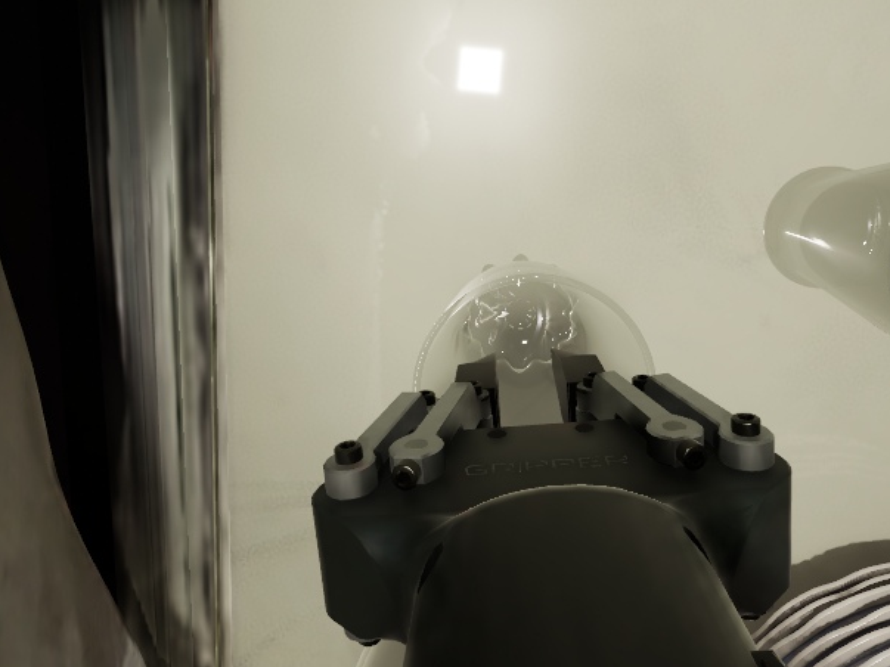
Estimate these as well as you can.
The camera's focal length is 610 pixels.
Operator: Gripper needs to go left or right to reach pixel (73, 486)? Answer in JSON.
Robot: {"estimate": "left"}
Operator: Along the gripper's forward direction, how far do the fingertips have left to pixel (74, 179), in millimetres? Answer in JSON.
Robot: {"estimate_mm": 105}
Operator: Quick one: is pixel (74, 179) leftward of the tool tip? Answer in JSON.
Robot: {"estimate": true}
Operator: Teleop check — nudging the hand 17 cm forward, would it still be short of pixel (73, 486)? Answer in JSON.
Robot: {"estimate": false}
